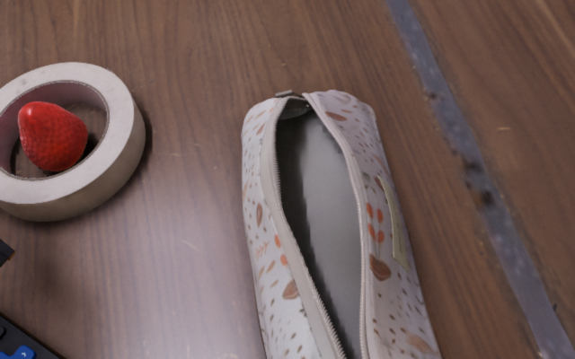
How wide is the red strawberry where the fingers would close on it? I need it in mm. Tell me briefly.
Answer:
Roughly 43 mm.
How far off is the red strawberry from whoever took this picture? I need it in mm. Tell me briefly.
Answer:
It's about 367 mm away.
how far the white pencil case at (324, 194) from the cream tape roll at (22, 195)
I need it in mm. Tell me briefly.
Answer:
I'd say 186 mm.
